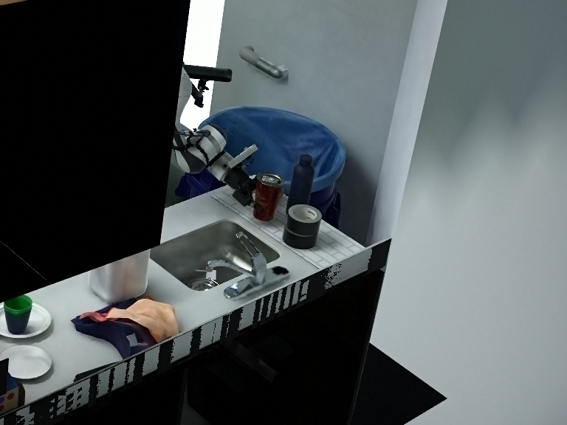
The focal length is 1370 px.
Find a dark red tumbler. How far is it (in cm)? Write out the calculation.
Pixel: (268, 195)
Edges: (254, 198), (278, 204)
Size in pixels = sqrt((278 - 254)^2 + (204 - 198)^2) = 25 px
Actual size ≈ 7.8 cm
Distance = focal length * actual size / size in pixels = 1370 * 7.8 / 25 = 427.4 cm
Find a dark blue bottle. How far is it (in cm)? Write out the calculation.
Pixel: (303, 191)
Edges: (290, 187), (311, 191)
Size in pixels = sqrt((311 - 290)^2 + (191 - 187)^2) = 21 px
Actual size ≈ 7.1 cm
Distance = focal length * actual size / size in pixels = 1370 * 7.1 / 21 = 463.2 cm
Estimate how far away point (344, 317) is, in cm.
462.6
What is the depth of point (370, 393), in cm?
526.6
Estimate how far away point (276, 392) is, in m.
4.878
